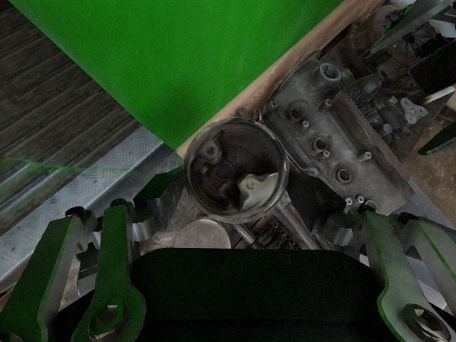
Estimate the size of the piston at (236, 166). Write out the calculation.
True span ≈ 7.6 cm
Endpoints: (236, 117), (236, 223)
Span in pixels = 223 - 117 = 106 px
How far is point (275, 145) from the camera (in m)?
0.117
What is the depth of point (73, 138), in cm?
42.1
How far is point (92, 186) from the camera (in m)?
0.378
